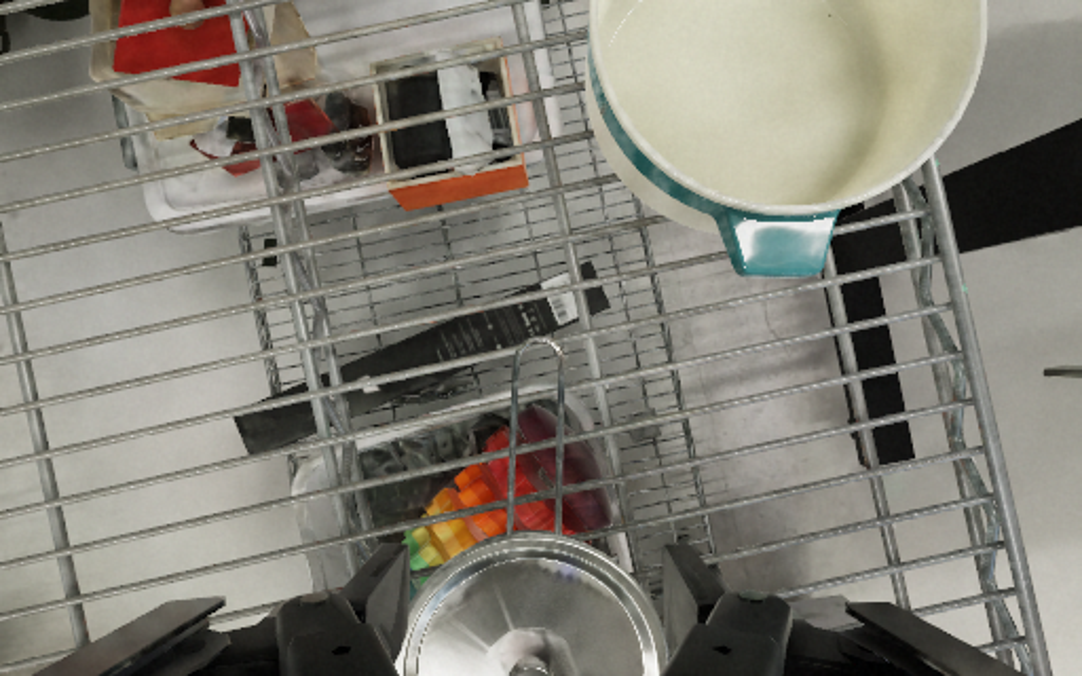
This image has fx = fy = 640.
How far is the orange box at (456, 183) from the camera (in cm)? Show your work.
Real span ~ 13.3 cm
Edge pixels: (393, 198), (525, 169)
Apparent span = sqrt((525 - 393)**2 + (198 - 169)**2) = 135 px
Distance = focal length * real span / apparent span = 640 * 13.3 / 135 = 63.1 cm
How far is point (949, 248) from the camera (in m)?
0.254
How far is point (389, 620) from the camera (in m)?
0.134
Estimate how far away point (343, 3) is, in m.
0.674
